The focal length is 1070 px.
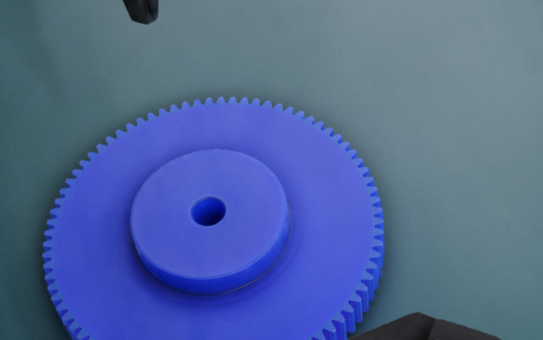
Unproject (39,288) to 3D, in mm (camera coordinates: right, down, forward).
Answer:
(-85, 43, 396)

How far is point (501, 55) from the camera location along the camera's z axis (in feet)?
1.452

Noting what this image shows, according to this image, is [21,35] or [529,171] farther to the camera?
[21,35]

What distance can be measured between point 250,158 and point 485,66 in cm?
11.4

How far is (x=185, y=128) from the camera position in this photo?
1.362ft

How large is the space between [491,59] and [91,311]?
19.3 centimetres

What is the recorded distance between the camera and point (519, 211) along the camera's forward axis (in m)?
0.396

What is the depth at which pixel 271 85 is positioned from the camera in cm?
44.5

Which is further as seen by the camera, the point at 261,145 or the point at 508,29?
the point at 508,29

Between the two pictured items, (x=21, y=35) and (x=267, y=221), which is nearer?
(x=267, y=221)

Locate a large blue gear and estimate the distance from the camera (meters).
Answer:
(274, 241), 0.368 meters

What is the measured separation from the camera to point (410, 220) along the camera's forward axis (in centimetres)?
39.8

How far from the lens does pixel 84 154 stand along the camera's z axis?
0.432 m

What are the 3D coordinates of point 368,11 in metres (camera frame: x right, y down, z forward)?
(0.042, -0.069, 0.465)

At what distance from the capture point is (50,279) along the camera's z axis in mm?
380

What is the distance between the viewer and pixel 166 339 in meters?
0.361

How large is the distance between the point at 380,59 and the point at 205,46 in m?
0.076

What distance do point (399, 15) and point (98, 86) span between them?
0.132 meters
